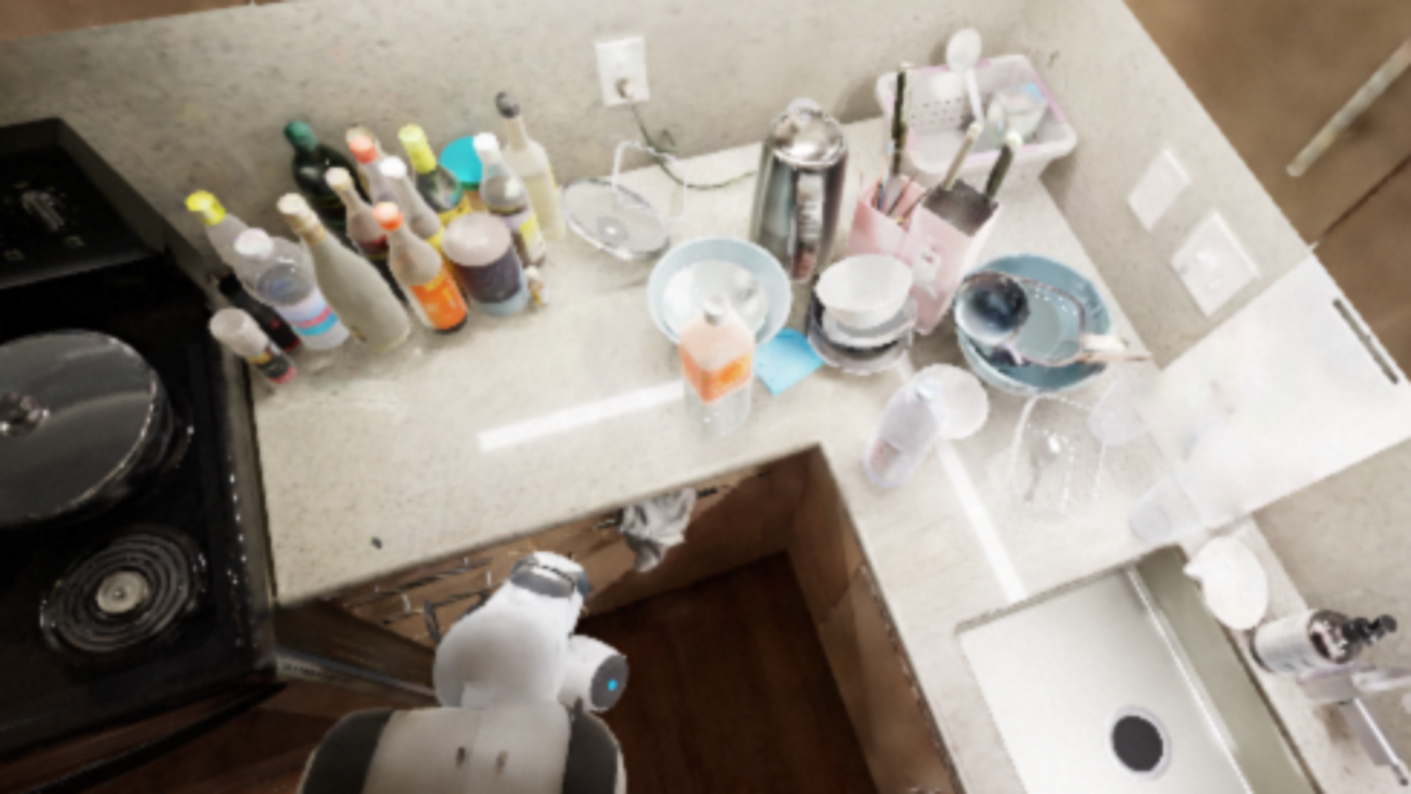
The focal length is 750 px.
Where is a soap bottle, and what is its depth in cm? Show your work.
Location: (1288, 651)
Opposite edges: (1249, 652), (1396, 625)
Apparent span = √((1396 − 1249)² + (652 − 625)²) = 149 px
Actual span ≈ 20.5 cm
Distance from the camera = focal length × actual span / apparent span = 750 × 20.5 / 149 = 103.2 cm
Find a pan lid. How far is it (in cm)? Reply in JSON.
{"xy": [59, 454], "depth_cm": 91.5}
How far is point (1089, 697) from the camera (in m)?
1.21
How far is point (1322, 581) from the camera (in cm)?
110.3
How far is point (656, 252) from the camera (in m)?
1.24
